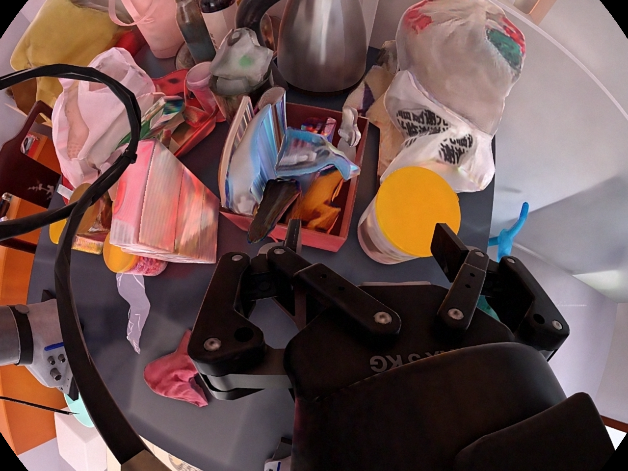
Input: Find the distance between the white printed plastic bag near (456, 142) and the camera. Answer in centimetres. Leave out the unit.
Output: 29.3
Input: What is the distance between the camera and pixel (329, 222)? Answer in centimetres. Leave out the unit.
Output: 28.9
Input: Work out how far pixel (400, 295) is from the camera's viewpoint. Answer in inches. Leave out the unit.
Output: 3.6
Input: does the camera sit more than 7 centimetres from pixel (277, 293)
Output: Yes
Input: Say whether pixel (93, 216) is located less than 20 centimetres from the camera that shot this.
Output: No
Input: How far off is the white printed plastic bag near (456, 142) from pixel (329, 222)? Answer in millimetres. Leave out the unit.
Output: 208
